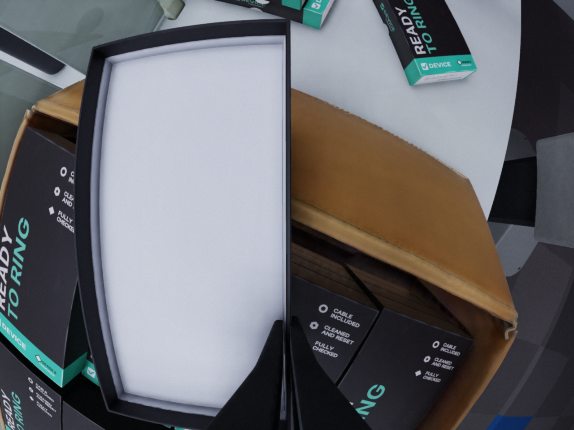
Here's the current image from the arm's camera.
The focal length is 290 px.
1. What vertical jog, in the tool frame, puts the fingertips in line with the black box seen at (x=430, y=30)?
Up by 17.1 cm
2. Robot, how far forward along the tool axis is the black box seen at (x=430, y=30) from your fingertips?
32.2 cm
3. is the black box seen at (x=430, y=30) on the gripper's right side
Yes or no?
Yes
